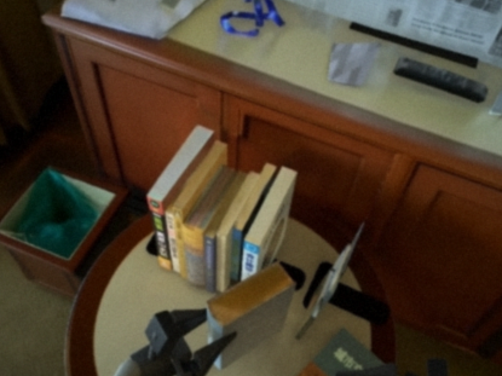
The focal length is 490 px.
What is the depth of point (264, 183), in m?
0.85
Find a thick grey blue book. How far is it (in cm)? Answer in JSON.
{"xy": [255, 305], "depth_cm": 70.4}
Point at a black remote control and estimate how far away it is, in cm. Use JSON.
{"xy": [466, 90], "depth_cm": 90.1}
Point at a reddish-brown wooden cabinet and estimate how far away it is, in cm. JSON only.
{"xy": [484, 275], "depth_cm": 103.6}
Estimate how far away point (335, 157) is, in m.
0.98
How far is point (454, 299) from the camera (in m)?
1.14
